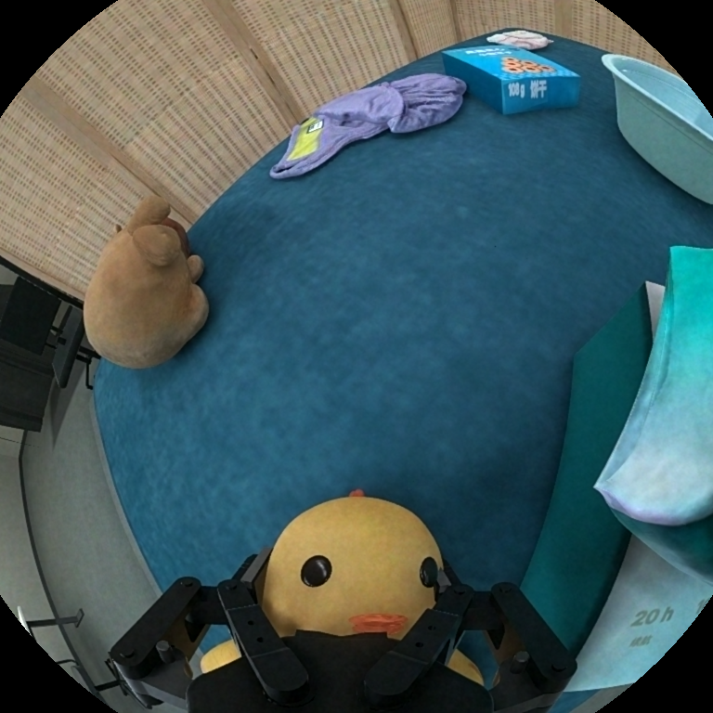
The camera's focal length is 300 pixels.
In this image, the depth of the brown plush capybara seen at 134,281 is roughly 0.197 meters.
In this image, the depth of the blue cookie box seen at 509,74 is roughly 0.201 meters.
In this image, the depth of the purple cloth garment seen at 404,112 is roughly 0.259 meters.
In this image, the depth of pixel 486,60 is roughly 0.224 meters.
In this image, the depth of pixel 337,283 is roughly 0.235 meters.
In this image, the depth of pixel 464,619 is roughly 0.079 meters.
